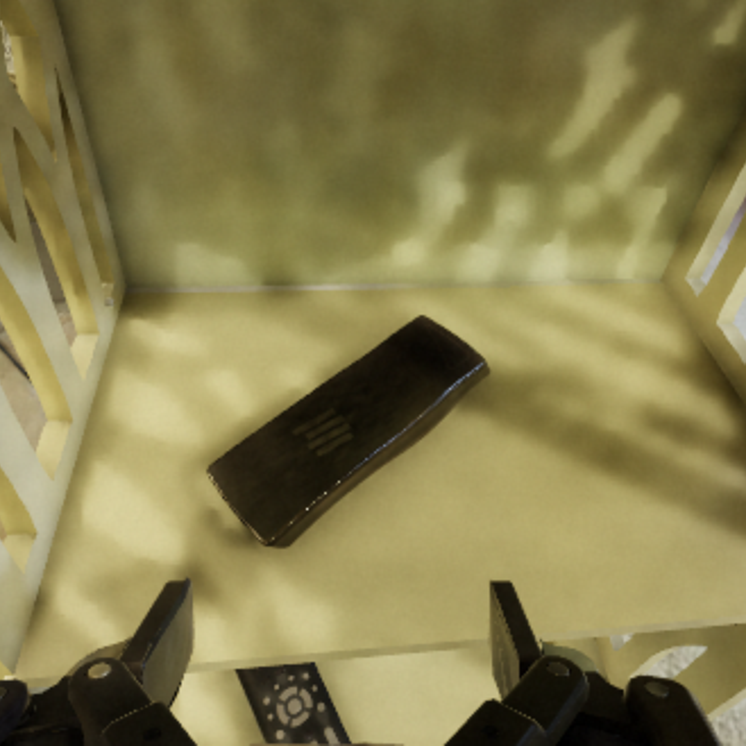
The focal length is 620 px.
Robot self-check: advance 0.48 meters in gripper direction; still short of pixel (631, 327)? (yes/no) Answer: no
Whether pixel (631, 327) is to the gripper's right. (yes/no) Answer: yes
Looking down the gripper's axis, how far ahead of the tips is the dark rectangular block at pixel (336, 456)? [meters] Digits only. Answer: 0.103
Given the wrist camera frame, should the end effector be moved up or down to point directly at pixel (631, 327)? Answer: up
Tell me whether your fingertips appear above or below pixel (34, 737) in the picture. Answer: above
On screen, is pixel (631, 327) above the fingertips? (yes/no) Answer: yes
